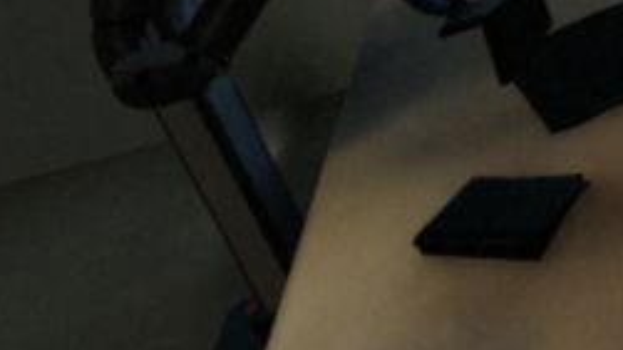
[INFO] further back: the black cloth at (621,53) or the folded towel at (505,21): the black cloth
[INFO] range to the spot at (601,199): 1.4 meters
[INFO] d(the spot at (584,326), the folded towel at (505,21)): 0.4 meters
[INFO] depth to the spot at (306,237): 1.6 meters
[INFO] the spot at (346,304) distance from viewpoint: 1.4 meters
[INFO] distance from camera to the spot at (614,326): 1.2 meters
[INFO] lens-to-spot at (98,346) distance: 3.0 meters
